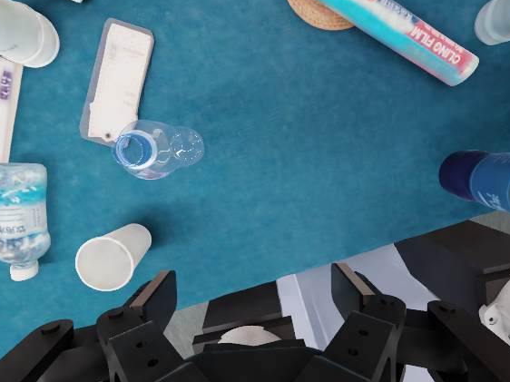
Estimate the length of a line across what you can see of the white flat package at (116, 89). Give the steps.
Real size ~ 17.4 cm
Opposite edges: (103, 144), (132, 24)
Apparent size = sqrt((132 - 103)**2 + (144 - 24)**2) = 123 px
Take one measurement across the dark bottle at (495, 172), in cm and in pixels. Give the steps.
Real size ~ 5.7 cm
Opposite edges: (494, 208), (497, 153)
Apparent size = sqrt((497 - 494)**2 + (208 - 153)**2) = 55 px
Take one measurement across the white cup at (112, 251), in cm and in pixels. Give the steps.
Real size ~ 6.9 cm
Opposite edges: (106, 234), (125, 283)
Apparent size = sqrt((125 - 106)**2 + (283 - 234)**2) = 53 px
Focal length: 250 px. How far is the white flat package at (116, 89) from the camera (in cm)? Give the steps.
Depth = focal length * real size / apparent size = 250 * 17.4 / 123 = 35.4 cm
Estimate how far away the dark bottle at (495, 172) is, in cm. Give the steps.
Depth = focal length * real size / apparent size = 250 * 5.7 / 55 = 25.9 cm
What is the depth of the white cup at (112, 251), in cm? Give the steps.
Depth = focal length * real size / apparent size = 250 * 6.9 / 53 = 32.5 cm
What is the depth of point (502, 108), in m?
0.392
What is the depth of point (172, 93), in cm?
36.7
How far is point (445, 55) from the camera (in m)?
0.337
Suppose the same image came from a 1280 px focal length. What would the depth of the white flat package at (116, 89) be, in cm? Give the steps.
Depth = focal length * real size / apparent size = 1280 * 17.4 / 123 = 181.1 cm
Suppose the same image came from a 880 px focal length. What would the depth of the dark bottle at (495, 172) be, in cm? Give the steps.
Depth = focal length * real size / apparent size = 880 * 5.7 / 55 = 91.2 cm
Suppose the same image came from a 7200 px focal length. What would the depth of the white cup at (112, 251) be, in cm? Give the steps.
Depth = focal length * real size / apparent size = 7200 * 6.9 / 53 = 937.4 cm
